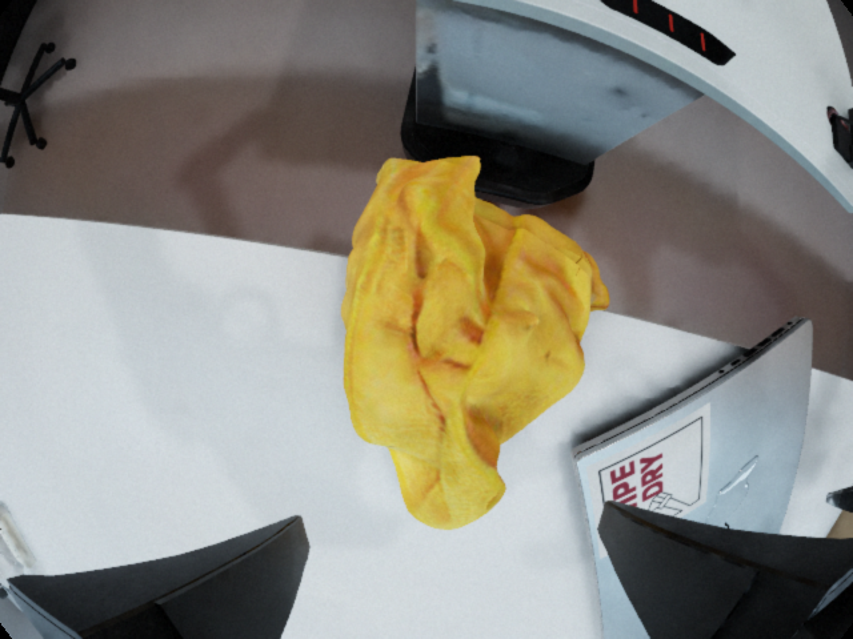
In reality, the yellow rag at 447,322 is 105 millimetres wide.
